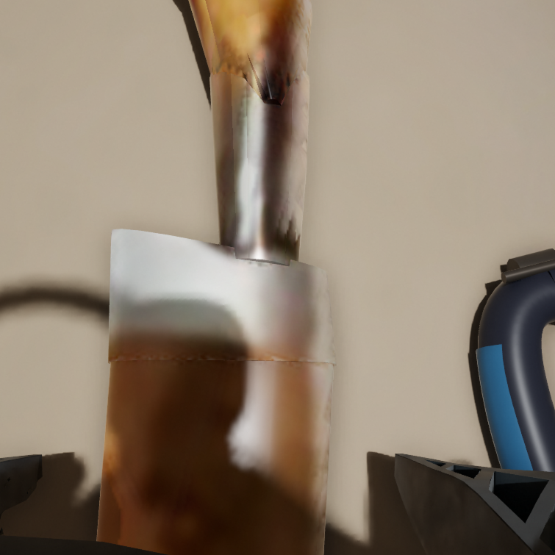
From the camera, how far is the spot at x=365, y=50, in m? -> 0.18
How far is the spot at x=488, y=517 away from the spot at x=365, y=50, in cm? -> 14
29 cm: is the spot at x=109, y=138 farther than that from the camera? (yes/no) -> no
